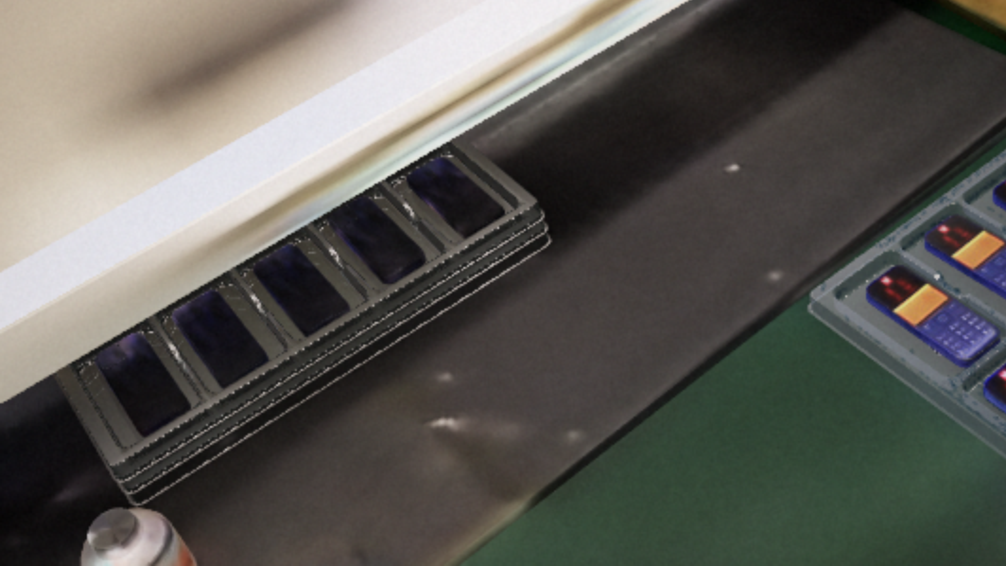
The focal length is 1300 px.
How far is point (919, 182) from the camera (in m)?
1.324
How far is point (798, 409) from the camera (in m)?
1.162
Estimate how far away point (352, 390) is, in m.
1.241
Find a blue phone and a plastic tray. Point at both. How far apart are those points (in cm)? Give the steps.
Blue phone: at (908, 311), depth ≈ 120.0 cm
Plastic tray: at (969, 404), depth ≈ 111.2 cm
Gap in the image plane ≈ 8.0 cm
Depth gap = 120.0 - 111.2 = 8.8 cm
Total distance = √(gap in the image plane² + depth gap²) = √(8.0² + 8.8²) = 11.9 cm
